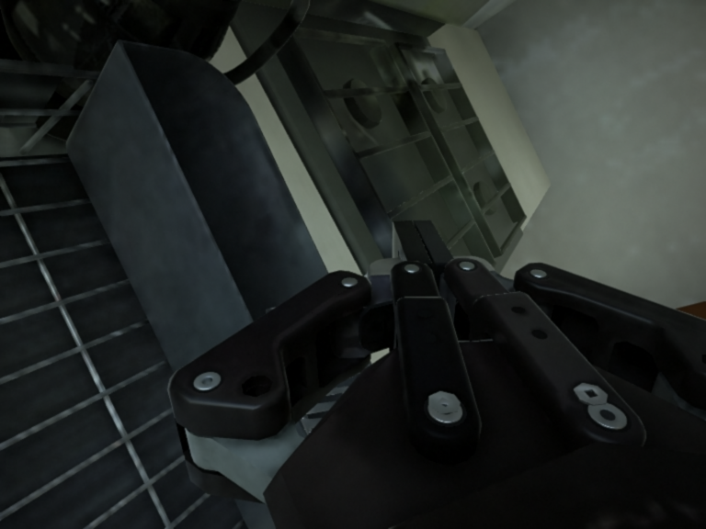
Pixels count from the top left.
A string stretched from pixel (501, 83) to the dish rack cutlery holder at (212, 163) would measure 1.698 m.
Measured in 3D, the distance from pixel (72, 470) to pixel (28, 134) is 0.247 m.
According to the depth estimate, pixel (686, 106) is 1.562 m from the camera.
